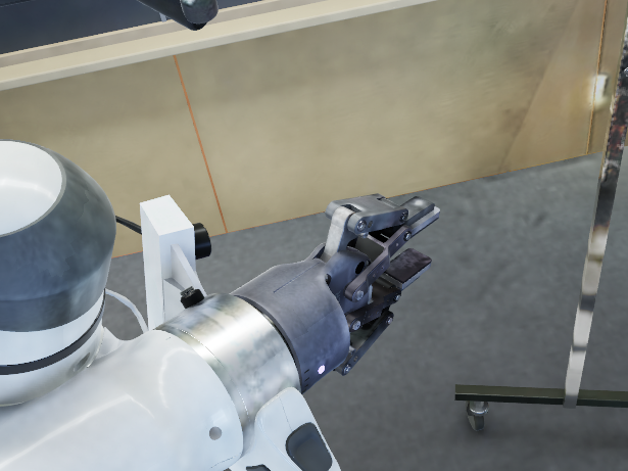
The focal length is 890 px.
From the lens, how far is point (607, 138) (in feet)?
4.245

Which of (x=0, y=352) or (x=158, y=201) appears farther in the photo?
(x=158, y=201)

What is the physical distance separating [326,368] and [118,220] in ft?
0.650

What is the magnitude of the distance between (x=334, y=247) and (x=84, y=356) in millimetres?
161

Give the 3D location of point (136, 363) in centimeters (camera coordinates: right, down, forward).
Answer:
(-9.2, 6.6, 46.1)

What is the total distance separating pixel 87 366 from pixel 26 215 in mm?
114

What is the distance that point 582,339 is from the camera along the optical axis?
1.630 m

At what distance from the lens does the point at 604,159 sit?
1.319 metres

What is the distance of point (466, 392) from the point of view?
72.21 inches

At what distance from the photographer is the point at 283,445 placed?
483 millimetres

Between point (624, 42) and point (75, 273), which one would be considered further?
point (624, 42)

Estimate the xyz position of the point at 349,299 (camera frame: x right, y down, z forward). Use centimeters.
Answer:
(2.2, 4.0, 55.4)

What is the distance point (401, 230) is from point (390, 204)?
0.067 feet

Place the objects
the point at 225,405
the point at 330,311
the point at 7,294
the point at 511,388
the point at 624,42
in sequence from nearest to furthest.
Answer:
the point at 7,294 → the point at 225,405 → the point at 330,311 → the point at 624,42 → the point at 511,388

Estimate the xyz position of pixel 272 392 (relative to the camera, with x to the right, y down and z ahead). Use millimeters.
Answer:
(-23, 85, 480)

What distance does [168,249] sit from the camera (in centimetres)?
53.0

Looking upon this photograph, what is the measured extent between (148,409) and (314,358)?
11.1 cm

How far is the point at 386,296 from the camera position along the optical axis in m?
0.603

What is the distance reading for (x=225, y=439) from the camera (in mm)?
462

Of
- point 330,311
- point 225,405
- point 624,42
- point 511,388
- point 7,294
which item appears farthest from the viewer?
point 511,388

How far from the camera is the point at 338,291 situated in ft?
1.807

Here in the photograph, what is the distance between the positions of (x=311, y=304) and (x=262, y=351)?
0.164ft

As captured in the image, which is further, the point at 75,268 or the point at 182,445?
the point at 182,445
